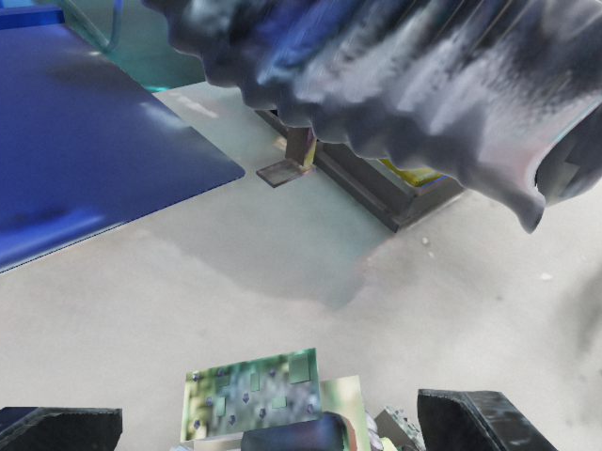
Q: Judging from the image, how far is pixel column 293, row 176 from pixel column 491, row 415? Give it in metres.
A: 0.203
Q: how far away is pixel column 578, row 252 from the camera in this shot
Give it in metres.
A: 0.240
Q: Who's closer to the camera, pixel column 293, row 176 or pixel column 191, row 85?
A: pixel column 293, row 176
Q: What's the depth of pixel column 419, row 347 in this frame? Give it in metres.
A: 0.181
Q: How far from the camera would you say pixel column 258, row 307 is? Give it in metres.
A: 0.186
Q: From where this photo was taken, how far away is pixel column 493, row 418? Give it in metres.
A: 0.061
